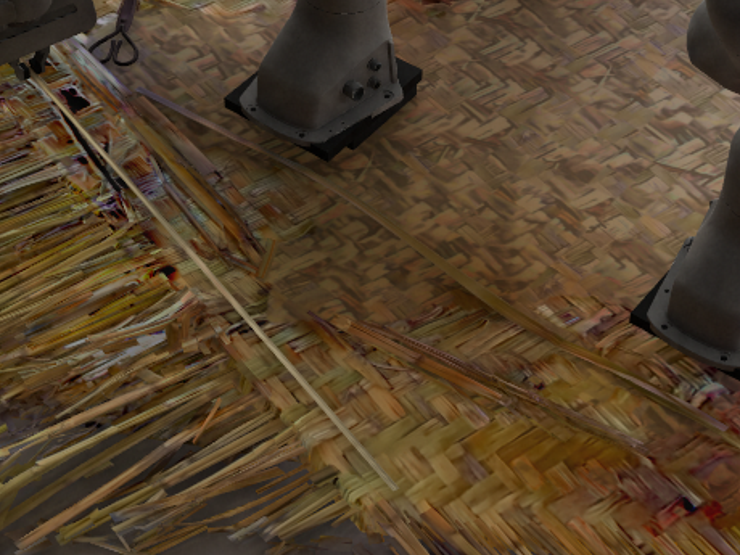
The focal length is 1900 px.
* **camera range to the surface at [427, 205]:** 2.43m
* **the surface at [427, 205]–the surface at [332, 295] distance:** 0.20m
* **Euclidean the surface at [60, 115]–the surface at [49, 338]:** 0.41m
